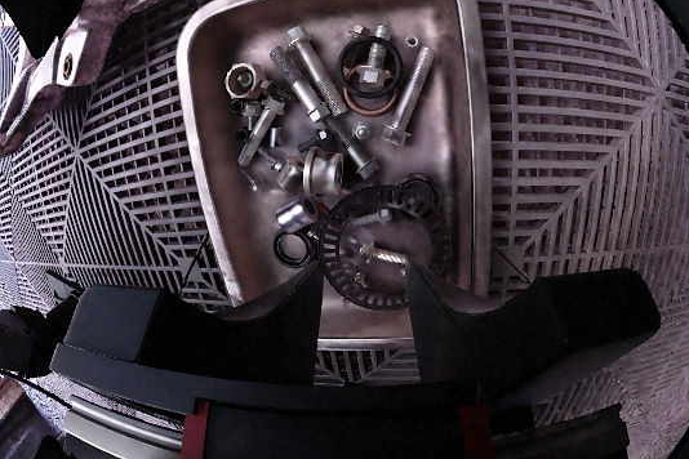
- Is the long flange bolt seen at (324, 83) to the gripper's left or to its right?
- left
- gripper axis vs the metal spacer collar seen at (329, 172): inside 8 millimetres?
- no
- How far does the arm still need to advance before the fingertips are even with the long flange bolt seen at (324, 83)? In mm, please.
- 101 millimetres
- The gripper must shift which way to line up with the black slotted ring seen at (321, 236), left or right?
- left
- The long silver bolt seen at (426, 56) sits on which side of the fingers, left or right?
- right
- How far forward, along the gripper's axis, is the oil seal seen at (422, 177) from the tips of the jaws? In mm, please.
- 71 millimetres
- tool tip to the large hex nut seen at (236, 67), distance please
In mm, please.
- 150 millimetres
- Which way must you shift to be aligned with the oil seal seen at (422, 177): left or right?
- right
